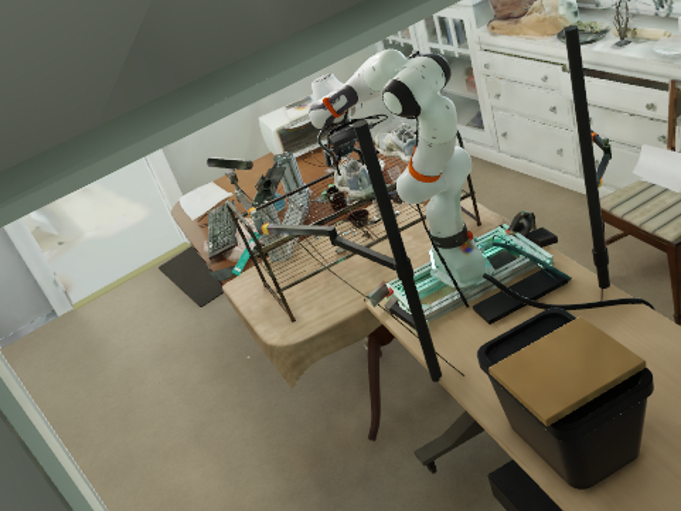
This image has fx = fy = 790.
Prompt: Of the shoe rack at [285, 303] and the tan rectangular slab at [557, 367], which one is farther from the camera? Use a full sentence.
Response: In this photo, of the tan rectangular slab at [557, 367] and the shoe rack at [285, 303], the more distant one is the shoe rack.

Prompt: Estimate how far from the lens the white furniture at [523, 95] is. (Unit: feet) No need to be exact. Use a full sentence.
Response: Along the camera's viewing axis, the white furniture at [523, 95] is 14 ft out.

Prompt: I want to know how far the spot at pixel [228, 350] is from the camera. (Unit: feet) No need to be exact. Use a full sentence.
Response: The spot at pixel [228, 350] lies at roughly 13 ft from the camera.

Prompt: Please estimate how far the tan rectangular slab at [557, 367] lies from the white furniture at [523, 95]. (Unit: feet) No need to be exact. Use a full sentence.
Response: From the tan rectangular slab at [557, 367] to the white furniture at [523, 95] it is 9 ft.

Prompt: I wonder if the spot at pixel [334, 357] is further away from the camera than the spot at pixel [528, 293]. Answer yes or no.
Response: yes

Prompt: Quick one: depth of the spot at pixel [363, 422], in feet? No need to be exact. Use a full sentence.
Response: As far as I can tell, the spot at pixel [363, 422] is 11 ft from the camera.

